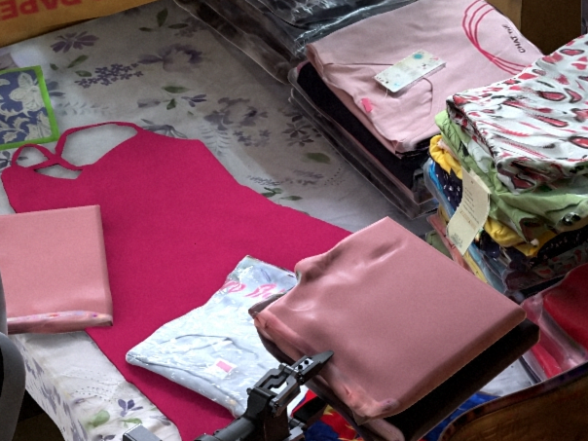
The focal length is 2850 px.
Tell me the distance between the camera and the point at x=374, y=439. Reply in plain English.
Around 3.04 meters.

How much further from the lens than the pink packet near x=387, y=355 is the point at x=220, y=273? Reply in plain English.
It's 0.53 meters farther away.

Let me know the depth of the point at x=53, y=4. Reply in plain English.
Roughly 3.99 meters.

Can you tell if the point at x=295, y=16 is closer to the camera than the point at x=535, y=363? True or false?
false

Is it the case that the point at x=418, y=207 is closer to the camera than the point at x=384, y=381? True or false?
false

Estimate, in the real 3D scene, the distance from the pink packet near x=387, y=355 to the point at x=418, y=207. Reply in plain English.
Approximately 0.62 meters.

